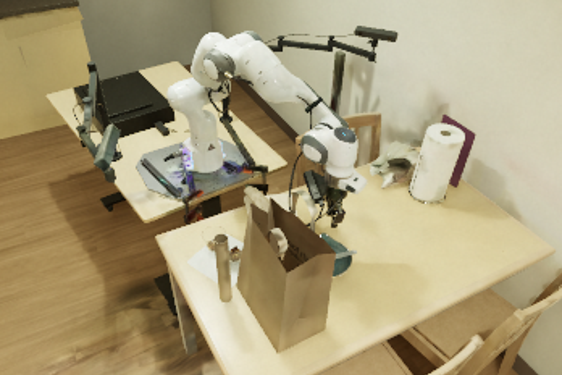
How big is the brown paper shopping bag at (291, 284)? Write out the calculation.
Physical size ~ 43.3 cm
Opposite edges: (260, 208), (313, 336)
Size in the image = sqrt((313 - 260)**2 + (336 - 208)**2) = 139 px
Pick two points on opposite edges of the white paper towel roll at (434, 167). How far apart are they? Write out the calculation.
Physical size ~ 31.3 cm
Opposite edges: (423, 200), (449, 124)
Size in the image = sqrt((449 - 423)**2 + (200 - 124)**2) = 80 px
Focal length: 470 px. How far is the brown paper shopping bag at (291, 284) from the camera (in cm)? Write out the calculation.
Depth = focal length * physical size / size in the image = 470 * 43.3 / 139 = 146.4 cm
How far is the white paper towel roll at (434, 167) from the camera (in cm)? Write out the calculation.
Depth = focal length * physical size / size in the image = 470 * 31.3 / 80 = 183.9 cm
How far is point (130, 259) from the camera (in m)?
2.737
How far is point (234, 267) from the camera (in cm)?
168.1
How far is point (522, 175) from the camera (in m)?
1.876
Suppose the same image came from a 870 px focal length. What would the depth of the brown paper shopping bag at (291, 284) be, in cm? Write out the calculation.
Depth = focal length * physical size / size in the image = 870 * 43.3 / 139 = 271.0 cm
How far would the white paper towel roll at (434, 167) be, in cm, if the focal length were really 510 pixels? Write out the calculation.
Depth = focal length * physical size / size in the image = 510 * 31.3 / 80 = 199.5 cm
